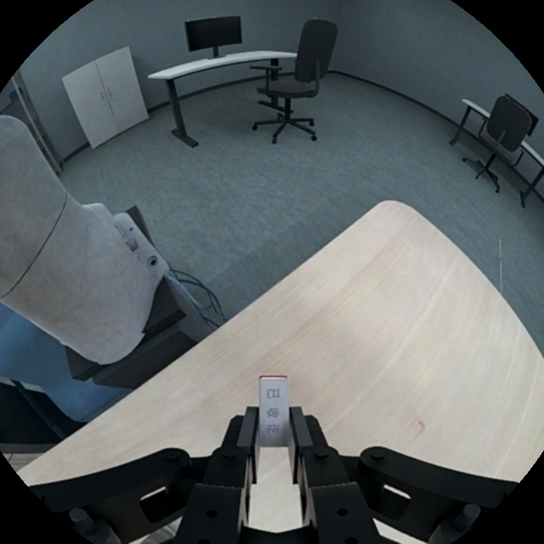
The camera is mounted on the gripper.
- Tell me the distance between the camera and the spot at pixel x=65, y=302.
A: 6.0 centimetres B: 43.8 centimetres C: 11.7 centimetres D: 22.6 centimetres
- C: 11.7 centimetres
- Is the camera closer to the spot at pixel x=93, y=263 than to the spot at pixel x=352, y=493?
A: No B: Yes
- A: No
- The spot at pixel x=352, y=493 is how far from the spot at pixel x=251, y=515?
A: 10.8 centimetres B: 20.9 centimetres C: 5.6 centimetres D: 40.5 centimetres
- B: 20.9 centimetres
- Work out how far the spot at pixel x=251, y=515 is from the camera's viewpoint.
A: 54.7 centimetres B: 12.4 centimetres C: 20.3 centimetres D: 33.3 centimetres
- B: 12.4 centimetres
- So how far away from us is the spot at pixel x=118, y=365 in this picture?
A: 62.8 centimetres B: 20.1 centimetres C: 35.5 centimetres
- B: 20.1 centimetres
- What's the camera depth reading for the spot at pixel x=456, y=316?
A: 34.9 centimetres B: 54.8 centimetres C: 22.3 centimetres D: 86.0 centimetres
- C: 22.3 centimetres
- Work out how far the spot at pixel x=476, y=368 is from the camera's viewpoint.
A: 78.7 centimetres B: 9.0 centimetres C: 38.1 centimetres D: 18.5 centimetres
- D: 18.5 centimetres
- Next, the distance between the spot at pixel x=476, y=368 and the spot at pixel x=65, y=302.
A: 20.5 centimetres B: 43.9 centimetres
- B: 43.9 centimetres
